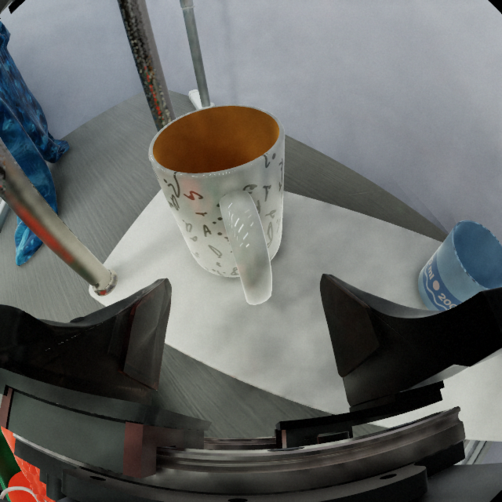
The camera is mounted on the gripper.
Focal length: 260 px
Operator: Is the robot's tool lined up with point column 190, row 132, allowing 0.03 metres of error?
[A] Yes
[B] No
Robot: [B] No
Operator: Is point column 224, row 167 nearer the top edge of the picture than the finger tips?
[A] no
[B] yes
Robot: [B] yes
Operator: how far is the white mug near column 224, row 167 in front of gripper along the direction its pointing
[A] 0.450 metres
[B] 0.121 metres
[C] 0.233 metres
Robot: [B] 0.121 metres
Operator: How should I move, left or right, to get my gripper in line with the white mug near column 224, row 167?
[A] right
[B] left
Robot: [B] left
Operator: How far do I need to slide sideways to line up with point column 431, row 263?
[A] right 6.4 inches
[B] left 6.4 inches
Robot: [A] right 6.4 inches
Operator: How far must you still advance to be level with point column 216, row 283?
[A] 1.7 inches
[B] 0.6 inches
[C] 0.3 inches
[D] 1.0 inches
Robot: [A] 1.7 inches
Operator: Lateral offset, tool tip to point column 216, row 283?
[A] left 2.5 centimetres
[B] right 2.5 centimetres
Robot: [A] left 2.5 centimetres
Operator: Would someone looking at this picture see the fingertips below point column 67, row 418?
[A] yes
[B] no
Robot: [B] no
